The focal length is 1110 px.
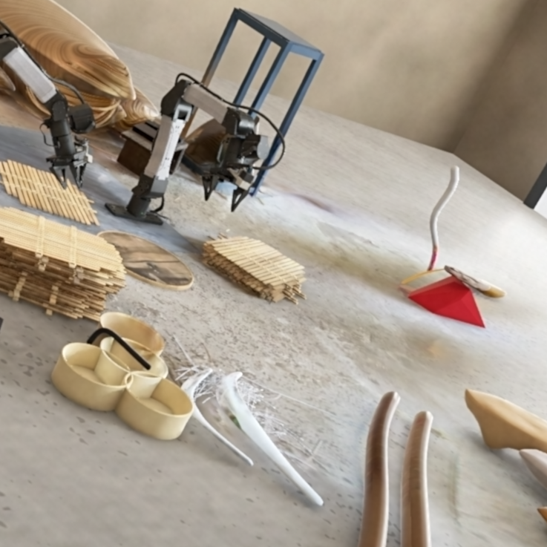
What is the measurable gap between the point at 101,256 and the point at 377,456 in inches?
32.07

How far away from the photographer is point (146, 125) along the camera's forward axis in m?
3.996

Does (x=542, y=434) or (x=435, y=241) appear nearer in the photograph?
(x=542, y=434)

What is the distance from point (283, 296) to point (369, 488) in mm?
1076

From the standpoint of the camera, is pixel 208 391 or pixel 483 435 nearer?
pixel 208 391

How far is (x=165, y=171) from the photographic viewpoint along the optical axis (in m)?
3.439

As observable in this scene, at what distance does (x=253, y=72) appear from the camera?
14.411ft

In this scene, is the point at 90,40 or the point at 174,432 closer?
the point at 174,432

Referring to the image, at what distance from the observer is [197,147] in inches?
170.77

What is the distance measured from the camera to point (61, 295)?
8.620ft

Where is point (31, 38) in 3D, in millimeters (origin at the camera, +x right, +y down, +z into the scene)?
(-884, -860, 4040)

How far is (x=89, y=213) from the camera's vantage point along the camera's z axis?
332.2 cm

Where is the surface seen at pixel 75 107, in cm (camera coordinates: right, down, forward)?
(-55.9, -46.9, 312.3)

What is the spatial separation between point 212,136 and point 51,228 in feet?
5.373

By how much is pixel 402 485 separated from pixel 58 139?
135.4cm

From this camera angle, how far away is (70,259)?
2581mm

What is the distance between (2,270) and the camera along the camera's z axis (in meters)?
2.579
